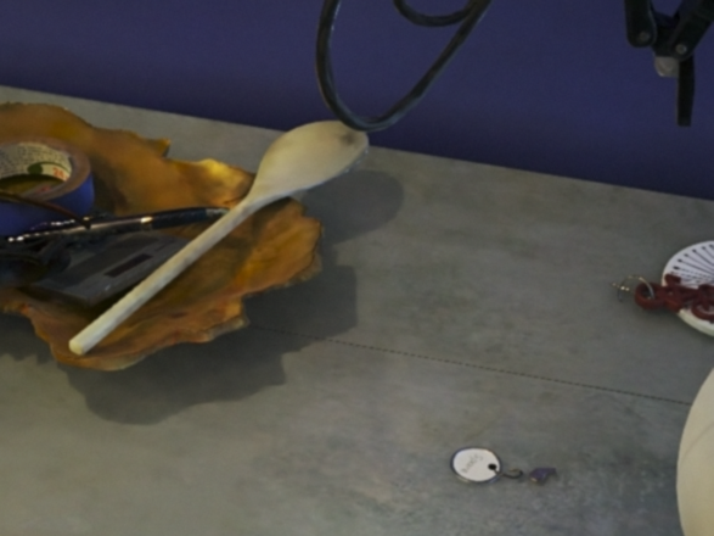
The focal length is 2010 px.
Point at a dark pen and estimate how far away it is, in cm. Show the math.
Position in the image: (169, 219)
Edges: (8, 239), (229, 208)
Size in pixels = √((229 - 8)² + (239 - 208)²) = 223 px
Real size ≈ 14.4 cm
Distance from the camera = focal length · real size / size in pixels = 2010 · 14.4 / 223 = 129.8 cm
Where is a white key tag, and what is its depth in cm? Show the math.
Position in the image: (481, 468)
Edges: (450, 461), (522, 472)
Size in pixels = √((522 - 450)² + (472 - 461)²) = 73 px
Real size ≈ 4.4 cm
Distance from the camera = focal length · real size / size in pixels = 2010 · 4.4 / 73 = 121.2 cm
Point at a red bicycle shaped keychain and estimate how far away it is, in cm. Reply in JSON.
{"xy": [679, 300], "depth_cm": 130.9}
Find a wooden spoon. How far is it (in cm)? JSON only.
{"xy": [292, 162], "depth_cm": 135.0}
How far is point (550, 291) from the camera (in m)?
1.333
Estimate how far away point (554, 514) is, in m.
1.173
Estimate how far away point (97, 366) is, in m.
1.186
